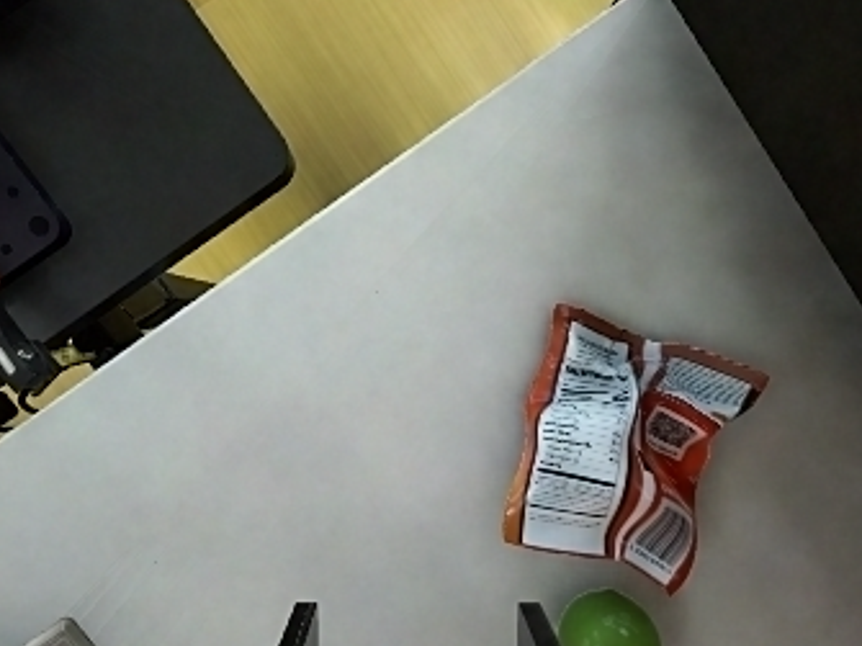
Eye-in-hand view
How much should the hand move in the plane normal to the approach direction to point right at pixel <783, 163>?
right by 22.7 cm, up by 19.4 cm
Which way is pixel <93, 63> from the fingertips, left or right, and how far?
left by 20.4 cm
Along the viewing direction, how far away is pixel <93, 63>?
30.3 cm
Along the approach direction, how far is pixel <783, 163> past the fingertips?
14.3 cm
Which one, up or down in the camera frame, makes the tool point straight at pixel <93, 63>?
up
